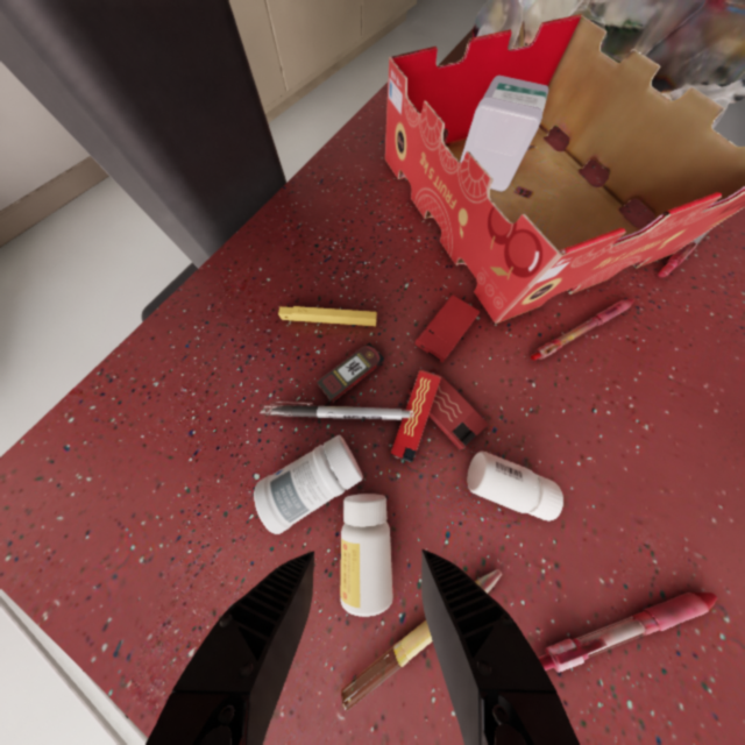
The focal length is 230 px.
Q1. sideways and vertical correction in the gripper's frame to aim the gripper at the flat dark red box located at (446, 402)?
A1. Right: 70 millimeters, up: 91 millimeters.

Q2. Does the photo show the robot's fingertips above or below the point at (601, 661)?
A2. Above.

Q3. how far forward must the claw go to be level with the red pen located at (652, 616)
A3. Approx. 43 millimeters.

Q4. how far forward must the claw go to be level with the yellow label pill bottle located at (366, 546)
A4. Approx. 26 millimeters.

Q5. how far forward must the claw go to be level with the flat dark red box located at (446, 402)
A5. Approx. 74 millimeters.

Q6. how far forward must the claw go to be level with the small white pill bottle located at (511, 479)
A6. Approx. 38 millimeters.

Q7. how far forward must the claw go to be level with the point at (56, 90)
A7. Approx. 21 millimeters.

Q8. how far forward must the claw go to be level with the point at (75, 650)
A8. Approx. 43 millimeters.

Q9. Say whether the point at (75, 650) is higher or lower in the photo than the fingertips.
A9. Lower.

